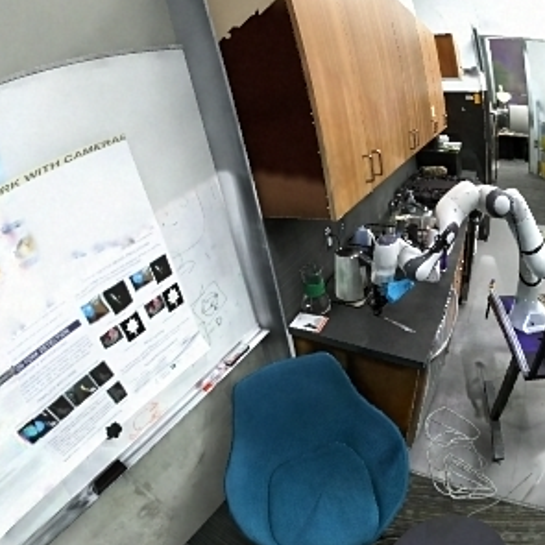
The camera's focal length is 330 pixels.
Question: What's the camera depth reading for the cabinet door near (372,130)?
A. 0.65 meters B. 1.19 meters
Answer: B.

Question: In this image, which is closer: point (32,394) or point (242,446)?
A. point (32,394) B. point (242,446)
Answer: A.

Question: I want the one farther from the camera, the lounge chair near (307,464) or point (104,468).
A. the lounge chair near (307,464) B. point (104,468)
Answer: A.

